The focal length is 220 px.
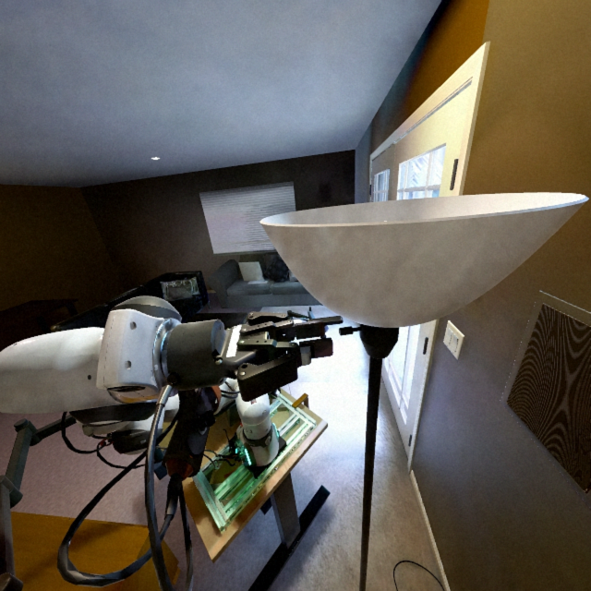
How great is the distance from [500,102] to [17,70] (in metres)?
1.976

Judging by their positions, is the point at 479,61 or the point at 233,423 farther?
the point at 233,423

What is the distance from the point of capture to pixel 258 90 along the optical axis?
144.8 centimetres

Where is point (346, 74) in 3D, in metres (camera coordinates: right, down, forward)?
(0.315, -1.361, 1.364)

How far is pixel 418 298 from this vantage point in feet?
0.495

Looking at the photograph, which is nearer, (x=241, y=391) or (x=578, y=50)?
(x=241, y=391)

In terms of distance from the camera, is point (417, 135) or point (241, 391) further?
point (417, 135)

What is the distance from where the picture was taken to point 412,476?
56.73 inches

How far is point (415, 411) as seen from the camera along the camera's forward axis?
1.372 m

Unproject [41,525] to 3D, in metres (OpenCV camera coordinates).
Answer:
(-1.225, 1.109, 1.066)

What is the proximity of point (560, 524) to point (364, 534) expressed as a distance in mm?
447

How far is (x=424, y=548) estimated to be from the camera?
117.7cm

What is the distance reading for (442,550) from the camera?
107.1cm

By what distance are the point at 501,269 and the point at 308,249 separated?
12.1 centimetres

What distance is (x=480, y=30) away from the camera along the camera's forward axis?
682 mm

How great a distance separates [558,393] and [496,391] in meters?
0.209

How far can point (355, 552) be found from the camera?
46.80 inches
